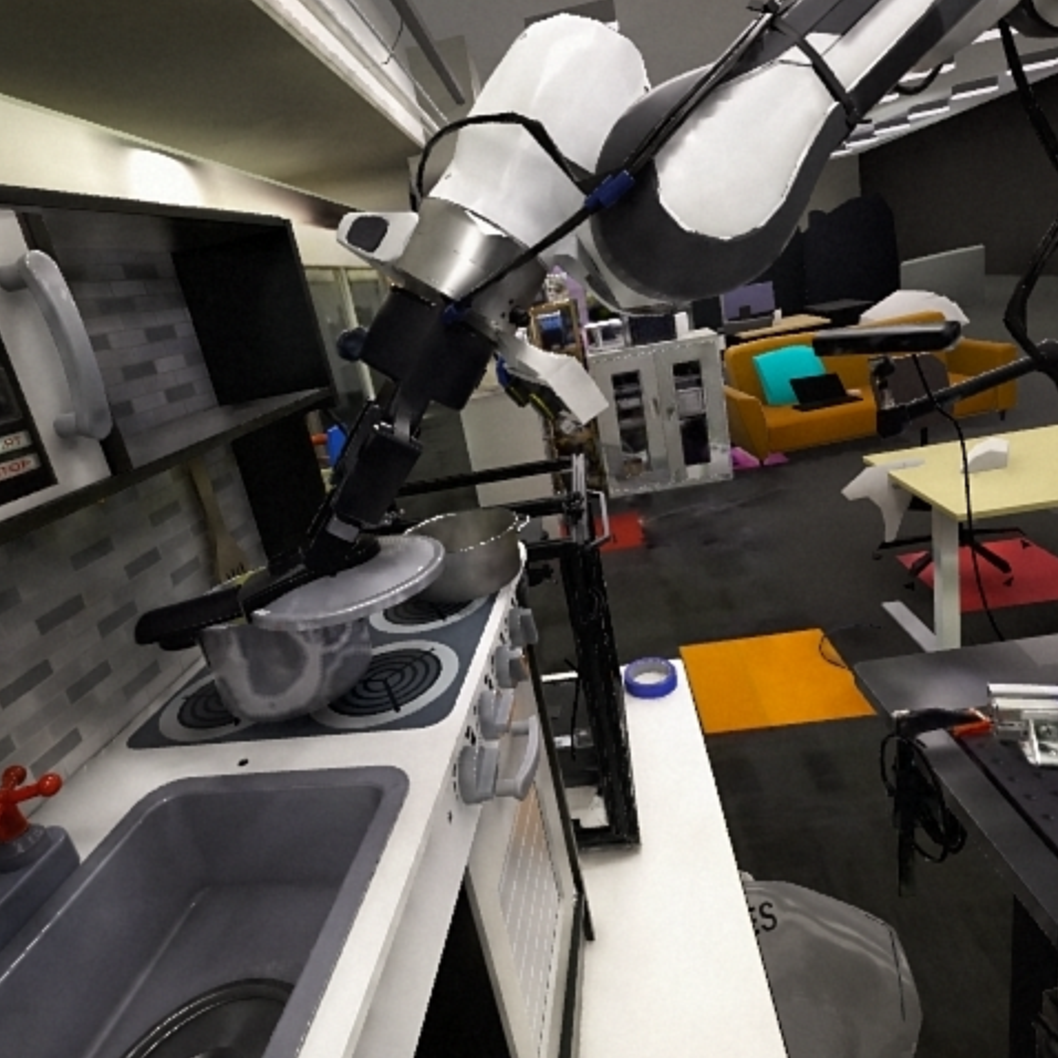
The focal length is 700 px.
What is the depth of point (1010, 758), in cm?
72.5
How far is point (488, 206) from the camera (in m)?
0.39
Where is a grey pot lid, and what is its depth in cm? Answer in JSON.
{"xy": [297, 594], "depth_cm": 42.0}
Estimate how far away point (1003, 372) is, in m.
1.03
